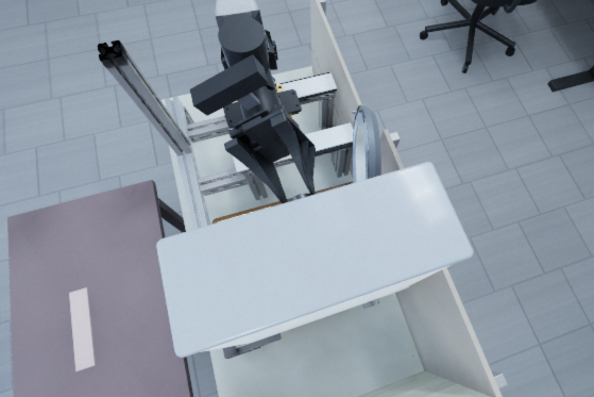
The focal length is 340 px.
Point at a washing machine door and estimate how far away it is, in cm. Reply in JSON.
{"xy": [363, 122], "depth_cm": 67.7}
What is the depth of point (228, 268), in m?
0.411
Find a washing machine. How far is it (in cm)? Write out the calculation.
Location: (214, 276)
Edges: (165, 302), (457, 217)
Size in pixels = sqrt((457 - 165)^2 + (302 - 217)^2) = 304 px
Real size: about 37.5 cm
Depth = focal length * real size / size in pixels = 340 * 37.5 / 304 = 41.9 cm
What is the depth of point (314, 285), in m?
0.410
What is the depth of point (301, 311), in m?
0.399
